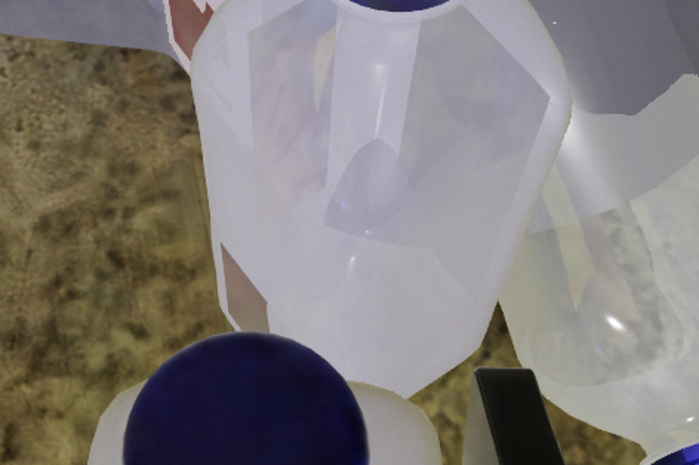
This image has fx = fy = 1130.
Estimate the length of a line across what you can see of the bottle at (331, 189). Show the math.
True size: about 7.3 cm
Endpoints: (207, 189), (542, 189)
Size in the image = 542 - 207 = 335 px
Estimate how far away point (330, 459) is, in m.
0.132
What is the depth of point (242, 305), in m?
0.296
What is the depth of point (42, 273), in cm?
34.4
